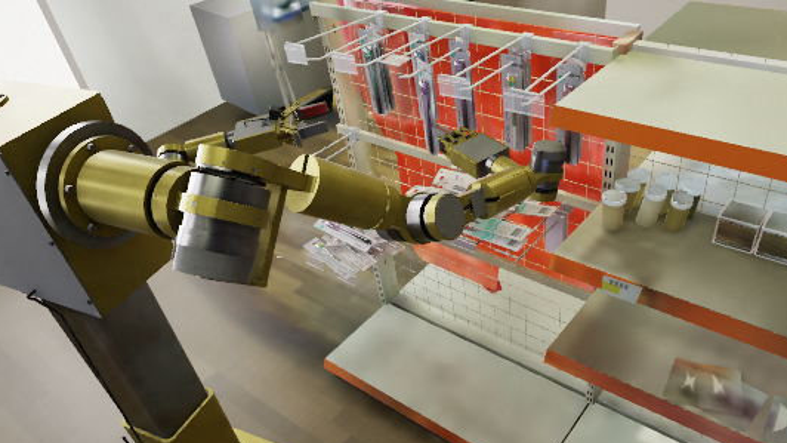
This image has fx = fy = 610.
The flat bag at pixel (716,385): how wide (m)? Just the number. 0.09
whats closer to the camera the label holder at pixel (533,105) or the flat bag at pixel (716,385) label holder
What's the camera depth reading for the packet at pixel (346,249) (m)? Just the number. 1.89
